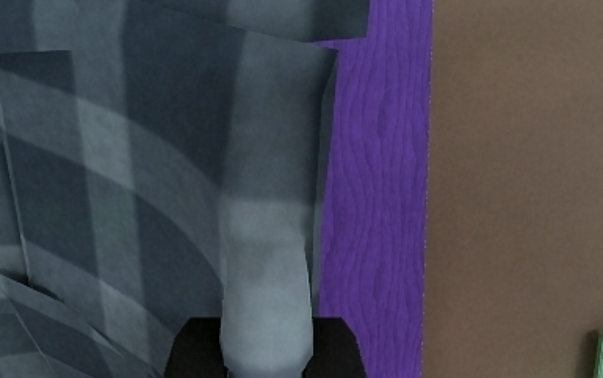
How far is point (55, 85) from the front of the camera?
0.154 meters

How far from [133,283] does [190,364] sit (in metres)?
0.057

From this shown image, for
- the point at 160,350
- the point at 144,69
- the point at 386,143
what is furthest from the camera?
the point at 386,143

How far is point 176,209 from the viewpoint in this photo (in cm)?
13.6

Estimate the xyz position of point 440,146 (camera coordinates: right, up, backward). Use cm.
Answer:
(6.7, 2.0, -40.3)

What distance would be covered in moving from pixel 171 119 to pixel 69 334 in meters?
0.080

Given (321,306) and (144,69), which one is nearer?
(144,69)

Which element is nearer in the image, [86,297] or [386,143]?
[86,297]

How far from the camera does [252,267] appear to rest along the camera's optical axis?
0.353 feet

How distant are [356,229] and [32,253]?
0.139m

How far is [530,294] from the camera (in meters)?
0.476

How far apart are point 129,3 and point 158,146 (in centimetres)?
2.3

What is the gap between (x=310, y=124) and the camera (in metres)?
0.113

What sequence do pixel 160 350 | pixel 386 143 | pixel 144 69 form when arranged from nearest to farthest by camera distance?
1. pixel 144 69
2. pixel 160 350
3. pixel 386 143

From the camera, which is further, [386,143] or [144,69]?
[386,143]

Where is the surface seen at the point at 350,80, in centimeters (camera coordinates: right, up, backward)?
(1.6, 3.5, -27.4)

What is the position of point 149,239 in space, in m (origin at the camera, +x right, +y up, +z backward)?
(-0.027, -0.009, -0.149)

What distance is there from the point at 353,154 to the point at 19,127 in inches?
5.48

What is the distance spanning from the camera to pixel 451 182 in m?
0.415

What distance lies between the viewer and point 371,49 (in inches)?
10.77

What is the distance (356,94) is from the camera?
277 millimetres

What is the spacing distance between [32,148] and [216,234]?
0.066 meters

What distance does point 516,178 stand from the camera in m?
0.436
